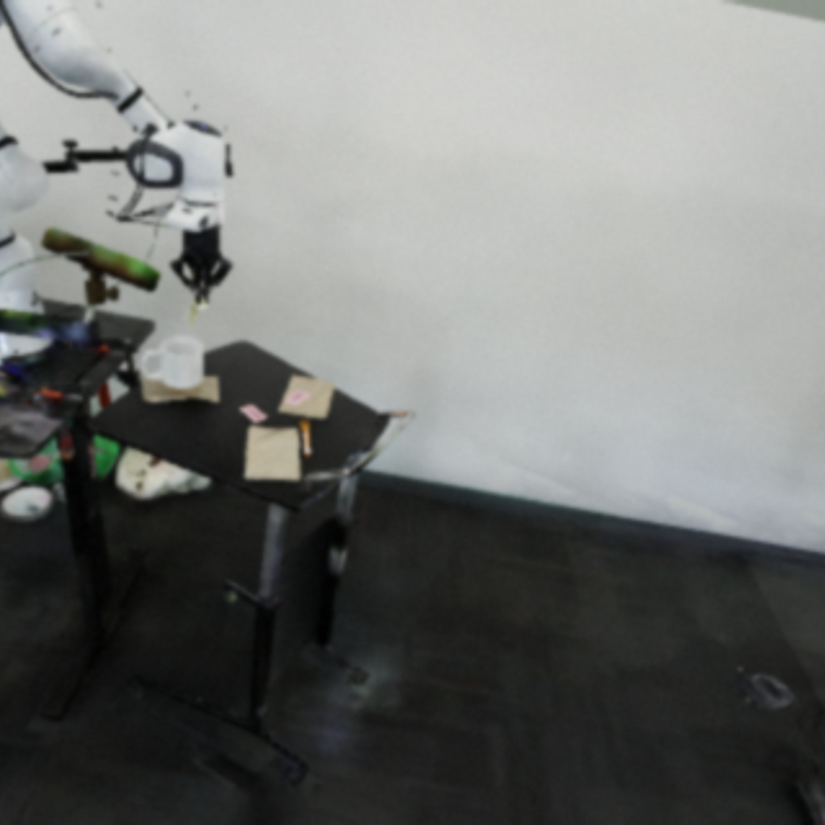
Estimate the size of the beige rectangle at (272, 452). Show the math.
Physical size: about 10.9 cm
Edge pixels: (244, 452), (299, 452)
Apparent size = 299 - 244 = 55 px
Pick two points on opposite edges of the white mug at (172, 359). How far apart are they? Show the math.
Physical size: about 12.9 cm
Edge pixels: (172, 338), (172, 396)
Apparent size = 396 - 338 = 58 px
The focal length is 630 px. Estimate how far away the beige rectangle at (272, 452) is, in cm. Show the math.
Distance = focal length * physical size / apparent size = 630 * 10.9 / 55 = 124.9 cm
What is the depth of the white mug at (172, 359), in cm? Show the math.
Distance = focal length * physical size / apparent size = 630 * 12.9 / 58 = 140.1 cm
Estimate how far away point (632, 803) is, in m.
1.815
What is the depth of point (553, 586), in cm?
245.0
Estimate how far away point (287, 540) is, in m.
2.432
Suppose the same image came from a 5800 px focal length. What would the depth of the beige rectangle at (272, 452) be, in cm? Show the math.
Distance = focal length * physical size / apparent size = 5800 * 10.9 / 55 = 1149.5 cm
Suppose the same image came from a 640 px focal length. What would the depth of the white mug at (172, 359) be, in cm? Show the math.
Distance = focal length * physical size / apparent size = 640 * 12.9 / 58 = 142.3 cm
